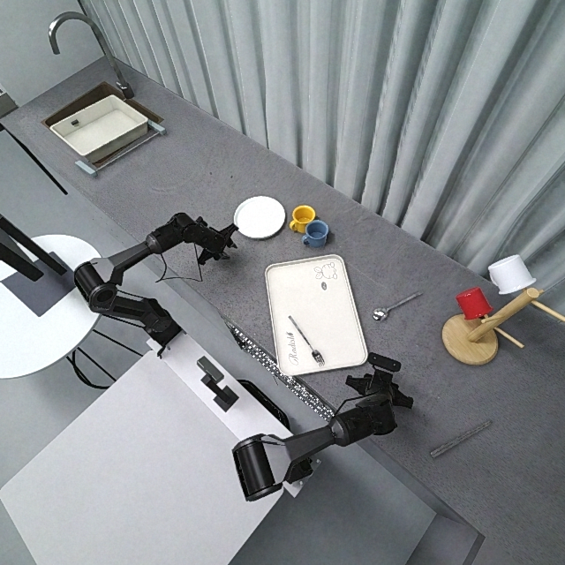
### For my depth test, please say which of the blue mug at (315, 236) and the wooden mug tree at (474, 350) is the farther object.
blue mug

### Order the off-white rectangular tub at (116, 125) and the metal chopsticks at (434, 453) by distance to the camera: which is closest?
metal chopsticks

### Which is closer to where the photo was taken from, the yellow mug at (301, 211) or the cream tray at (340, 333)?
cream tray

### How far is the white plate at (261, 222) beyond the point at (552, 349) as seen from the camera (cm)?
26.1

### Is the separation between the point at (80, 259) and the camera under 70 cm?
No.

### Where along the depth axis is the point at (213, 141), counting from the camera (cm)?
146.2

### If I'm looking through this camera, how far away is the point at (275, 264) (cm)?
115.9

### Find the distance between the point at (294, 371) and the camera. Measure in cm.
101.1

